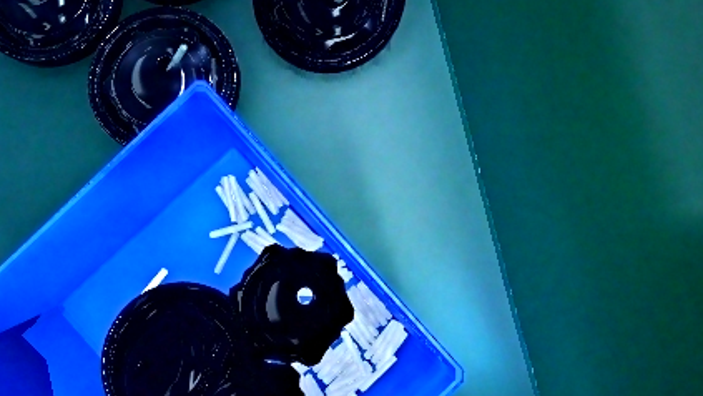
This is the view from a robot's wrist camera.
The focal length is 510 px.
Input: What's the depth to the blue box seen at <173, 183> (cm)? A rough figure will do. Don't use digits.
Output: nineteen centimetres
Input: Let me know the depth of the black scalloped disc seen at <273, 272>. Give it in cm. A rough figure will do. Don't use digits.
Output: nineteen centimetres
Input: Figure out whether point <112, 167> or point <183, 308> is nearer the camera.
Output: point <112, 167>
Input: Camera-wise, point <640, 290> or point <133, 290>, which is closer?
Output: point <133, 290>
